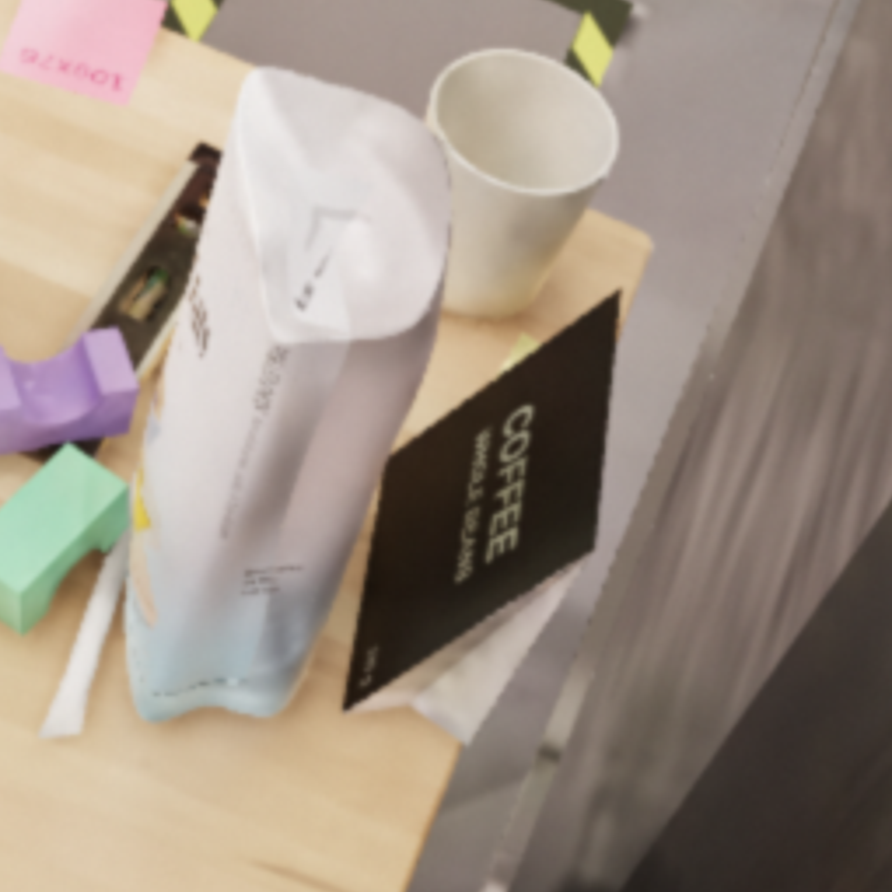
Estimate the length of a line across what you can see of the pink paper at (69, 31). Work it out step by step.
Real size ~ 7.4 cm
Edge pixels: (18, 14), (146, 57)
Apparent size = sqrt((146 - 18)**2 + (57 - 14)**2) = 135 px
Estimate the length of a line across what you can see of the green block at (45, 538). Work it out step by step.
Real size ~ 4.2 cm
Edge pixels: (6, 500), (73, 566)
Apparent size = sqrt((73 - 6)**2 + (566 - 500)**2) = 94 px
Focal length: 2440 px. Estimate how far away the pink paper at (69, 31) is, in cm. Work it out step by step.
Depth = focal length * real size / apparent size = 2440 * 7.4 / 135 = 133.7 cm
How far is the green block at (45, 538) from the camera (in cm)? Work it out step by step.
Depth = focal length * real size / apparent size = 2440 * 4.2 / 94 = 109.0 cm
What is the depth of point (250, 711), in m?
1.110
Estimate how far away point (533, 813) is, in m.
2.291
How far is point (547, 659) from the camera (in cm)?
241.0
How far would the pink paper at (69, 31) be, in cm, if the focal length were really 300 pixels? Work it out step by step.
Depth = focal length * real size / apparent size = 300 * 7.4 / 135 = 16.4 cm
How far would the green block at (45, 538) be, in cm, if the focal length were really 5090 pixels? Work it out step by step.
Depth = focal length * real size / apparent size = 5090 * 4.2 / 94 = 227.4 cm
